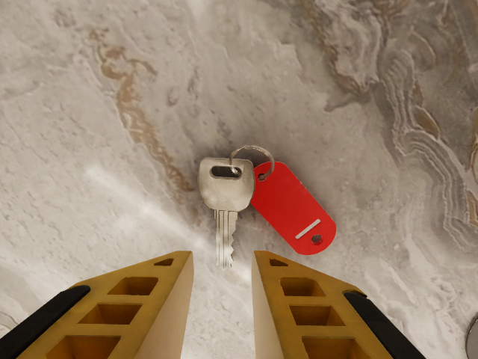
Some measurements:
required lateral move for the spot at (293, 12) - Right.
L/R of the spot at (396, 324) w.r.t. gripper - Right.
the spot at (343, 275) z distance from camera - 13 cm.
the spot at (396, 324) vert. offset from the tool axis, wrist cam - 6 cm down.
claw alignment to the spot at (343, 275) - 6 cm right; 3 cm down.
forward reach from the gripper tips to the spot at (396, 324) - 1 cm.
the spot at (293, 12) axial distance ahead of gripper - 4 cm.
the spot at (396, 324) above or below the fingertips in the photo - Below.
